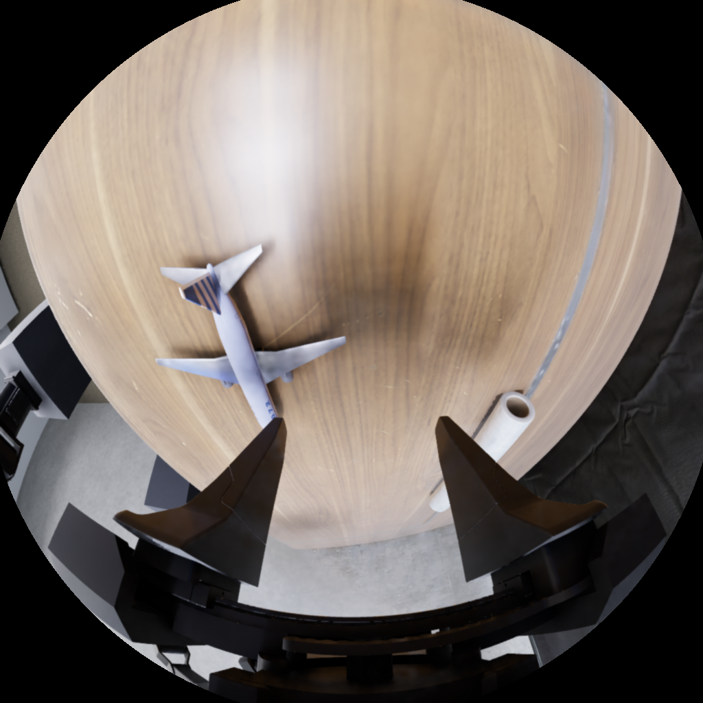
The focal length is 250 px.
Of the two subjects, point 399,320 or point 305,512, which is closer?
point 399,320

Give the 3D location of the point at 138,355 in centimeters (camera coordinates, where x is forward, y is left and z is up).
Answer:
(14.7, 16.4, -0.3)

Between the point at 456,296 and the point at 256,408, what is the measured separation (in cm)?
15.4

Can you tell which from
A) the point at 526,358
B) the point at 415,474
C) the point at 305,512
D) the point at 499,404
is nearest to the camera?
the point at 526,358

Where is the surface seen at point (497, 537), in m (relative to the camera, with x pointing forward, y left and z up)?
(0.055, -0.045, -0.058)

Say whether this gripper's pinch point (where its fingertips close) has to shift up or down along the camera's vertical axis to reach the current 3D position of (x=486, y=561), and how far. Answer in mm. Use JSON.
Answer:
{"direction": "down", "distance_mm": 38}

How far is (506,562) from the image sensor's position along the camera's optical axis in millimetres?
47

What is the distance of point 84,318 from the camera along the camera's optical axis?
116mm

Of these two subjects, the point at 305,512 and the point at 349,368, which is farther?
the point at 305,512

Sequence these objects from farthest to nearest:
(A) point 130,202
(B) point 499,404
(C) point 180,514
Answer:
(B) point 499,404, (A) point 130,202, (C) point 180,514

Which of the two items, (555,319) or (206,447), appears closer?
(555,319)

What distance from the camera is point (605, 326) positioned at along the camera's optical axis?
20.1 centimetres

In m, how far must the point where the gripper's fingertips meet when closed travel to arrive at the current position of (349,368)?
0.076

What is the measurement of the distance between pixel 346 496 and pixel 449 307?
338mm

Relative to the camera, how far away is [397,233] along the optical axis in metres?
0.125

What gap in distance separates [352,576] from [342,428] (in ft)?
3.040

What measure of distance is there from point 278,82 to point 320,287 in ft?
0.381

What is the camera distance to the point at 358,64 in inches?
2.48

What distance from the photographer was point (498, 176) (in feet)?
0.343

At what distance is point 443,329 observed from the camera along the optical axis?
0.171m

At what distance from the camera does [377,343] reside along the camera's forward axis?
171 millimetres

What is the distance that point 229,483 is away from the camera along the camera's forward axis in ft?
0.222

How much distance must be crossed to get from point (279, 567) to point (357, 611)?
1.158 ft

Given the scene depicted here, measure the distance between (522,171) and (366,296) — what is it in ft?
0.425

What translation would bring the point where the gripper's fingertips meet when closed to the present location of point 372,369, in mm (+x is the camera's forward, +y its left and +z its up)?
(77, -11, 20)

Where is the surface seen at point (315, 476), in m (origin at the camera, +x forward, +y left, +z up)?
(0.296, 0.046, -0.159)

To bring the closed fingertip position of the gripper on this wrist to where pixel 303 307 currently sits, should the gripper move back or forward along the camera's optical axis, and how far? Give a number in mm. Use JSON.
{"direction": "forward", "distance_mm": 37}
